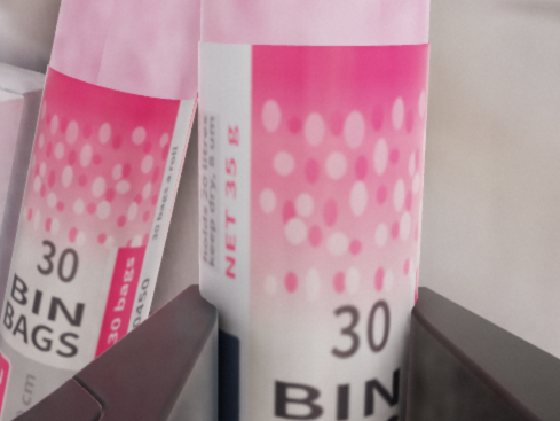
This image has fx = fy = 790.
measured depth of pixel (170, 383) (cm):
7.3
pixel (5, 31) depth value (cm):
15.4
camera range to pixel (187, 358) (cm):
7.9
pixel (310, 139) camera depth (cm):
8.5
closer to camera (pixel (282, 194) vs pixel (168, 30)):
pixel (282, 194)
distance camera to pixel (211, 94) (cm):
9.1
